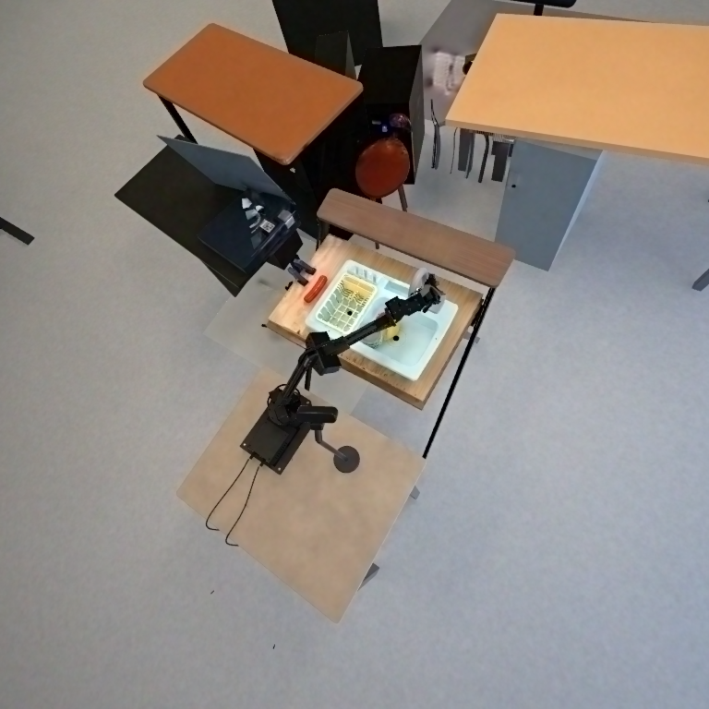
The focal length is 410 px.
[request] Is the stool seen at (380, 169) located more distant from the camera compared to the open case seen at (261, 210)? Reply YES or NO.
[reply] YES
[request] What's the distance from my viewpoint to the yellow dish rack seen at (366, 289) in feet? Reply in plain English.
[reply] Maybe 4.2 ft.
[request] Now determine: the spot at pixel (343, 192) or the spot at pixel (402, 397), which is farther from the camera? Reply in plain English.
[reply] The farther one is the spot at pixel (343, 192).
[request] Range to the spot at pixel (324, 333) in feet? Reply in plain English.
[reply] 3.3 ft from the camera.
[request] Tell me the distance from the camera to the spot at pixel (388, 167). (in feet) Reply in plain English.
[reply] The spot at pixel (388, 167) sits about 6.3 ft away.
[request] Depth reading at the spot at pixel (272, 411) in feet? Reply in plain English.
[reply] Maybe 3.9 ft.
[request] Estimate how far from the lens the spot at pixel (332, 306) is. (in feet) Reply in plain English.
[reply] 4.2 ft from the camera.
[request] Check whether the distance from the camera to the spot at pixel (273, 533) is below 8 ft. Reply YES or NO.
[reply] YES
